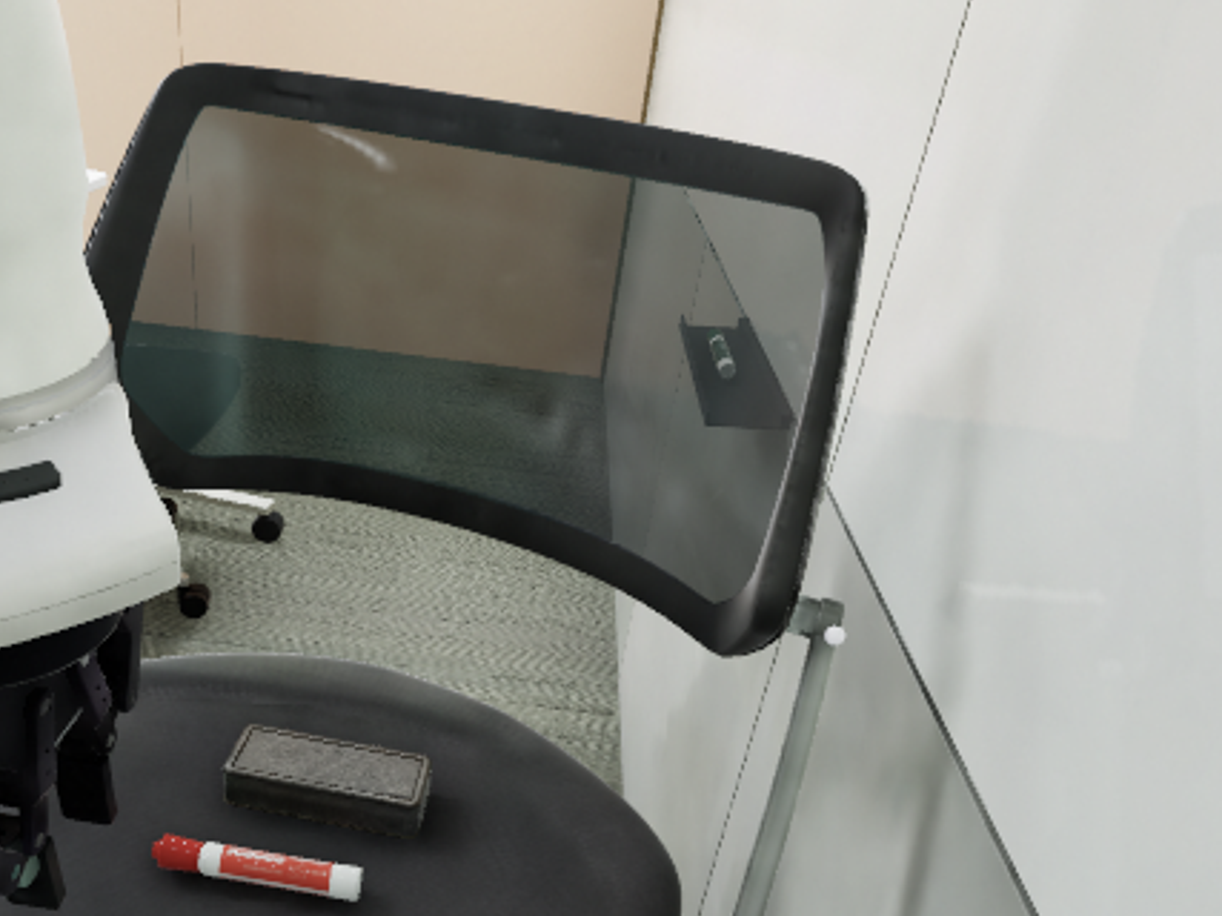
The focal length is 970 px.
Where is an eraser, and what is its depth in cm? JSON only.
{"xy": [279, 768], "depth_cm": 60.9}
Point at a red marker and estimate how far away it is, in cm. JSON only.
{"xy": [227, 854], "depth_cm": 55.4}
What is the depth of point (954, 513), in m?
0.54
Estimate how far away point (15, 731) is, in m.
0.32
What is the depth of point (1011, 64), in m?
0.54
